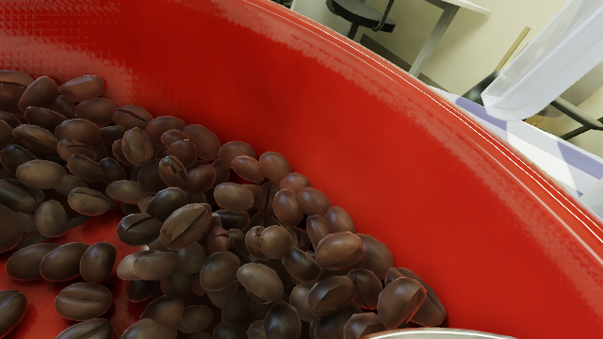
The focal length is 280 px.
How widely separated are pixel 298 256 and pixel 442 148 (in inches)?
1.32

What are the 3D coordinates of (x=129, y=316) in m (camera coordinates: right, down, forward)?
(-0.034, 0.030, 0.055)

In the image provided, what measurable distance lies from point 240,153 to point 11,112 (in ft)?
0.184

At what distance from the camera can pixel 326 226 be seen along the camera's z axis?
0.201 ft

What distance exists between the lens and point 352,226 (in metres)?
0.061

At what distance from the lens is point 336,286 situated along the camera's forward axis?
47 millimetres

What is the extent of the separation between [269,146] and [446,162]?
45 millimetres

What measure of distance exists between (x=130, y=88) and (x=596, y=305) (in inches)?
3.94

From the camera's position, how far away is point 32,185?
0.197 ft

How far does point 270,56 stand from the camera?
0.226 ft

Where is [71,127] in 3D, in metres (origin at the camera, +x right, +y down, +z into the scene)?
(-0.054, -0.010, 0.065)

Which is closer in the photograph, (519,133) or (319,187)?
(319,187)

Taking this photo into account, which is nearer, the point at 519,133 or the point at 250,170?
the point at 250,170

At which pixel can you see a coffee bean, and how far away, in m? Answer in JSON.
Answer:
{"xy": [105, 251], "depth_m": 0.055}

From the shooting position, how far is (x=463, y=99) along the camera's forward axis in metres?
0.240

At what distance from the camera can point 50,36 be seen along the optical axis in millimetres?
68

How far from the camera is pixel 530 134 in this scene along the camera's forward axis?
229 mm

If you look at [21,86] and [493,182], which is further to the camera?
[21,86]

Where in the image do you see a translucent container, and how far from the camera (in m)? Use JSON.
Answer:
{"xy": [541, 65], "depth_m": 0.062}
